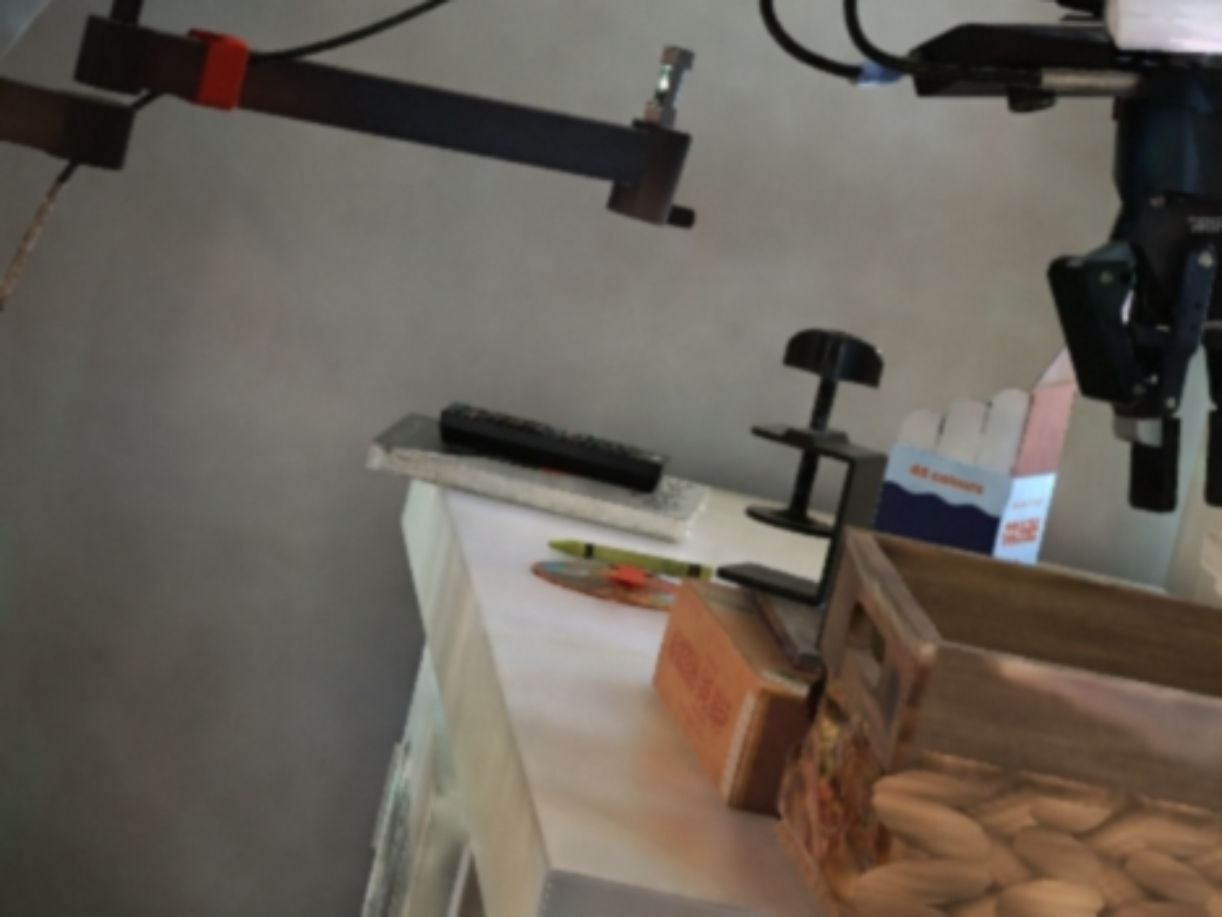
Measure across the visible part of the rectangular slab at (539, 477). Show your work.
Actual span ≈ 18.4 cm
Edges: (376, 437), (699, 517)
Span in the image = √((699 − 376)² + (517 − 437)²) = 333 px
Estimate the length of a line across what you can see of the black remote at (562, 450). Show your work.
Actual span ≈ 12.8 cm
Edges: (441, 420), (662, 475)
Span in the image = √((662 − 441)² + (475 − 420)²) = 228 px
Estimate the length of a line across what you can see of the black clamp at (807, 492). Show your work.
Actual span ≈ 12.1 cm
Edges: (781, 598), (847, 334)
Span in the image = √((847 − 781)² + (598 − 334)²) = 272 px
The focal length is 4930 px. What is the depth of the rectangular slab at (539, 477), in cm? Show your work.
Distance from the camera = focal length × actual span / span in the image = 4930 × 18.4 / 333 = 272.4 cm
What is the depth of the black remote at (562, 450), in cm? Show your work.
Distance from the camera = focal length × actual span / span in the image = 4930 × 12.8 / 228 = 276.8 cm
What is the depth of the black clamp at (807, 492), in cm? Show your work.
Distance from the camera = focal length × actual span / span in the image = 4930 × 12.1 / 272 = 219.3 cm
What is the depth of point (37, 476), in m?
2.937
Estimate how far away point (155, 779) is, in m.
2.972
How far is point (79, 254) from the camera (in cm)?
292.1
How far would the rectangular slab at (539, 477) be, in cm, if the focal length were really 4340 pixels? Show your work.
Distance from the camera = focal length × actual span / span in the image = 4340 × 18.4 / 333 = 239.8 cm
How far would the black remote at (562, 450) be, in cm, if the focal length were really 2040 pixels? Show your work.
Distance from the camera = focal length × actual span / span in the image = 2040 × 12.8 / 228 = 114.5 cm
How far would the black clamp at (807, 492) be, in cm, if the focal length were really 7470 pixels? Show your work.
Distance from the camera = focal length × actual span / span in the image = 7470 × 12.1 / 272 = 332.3 cm
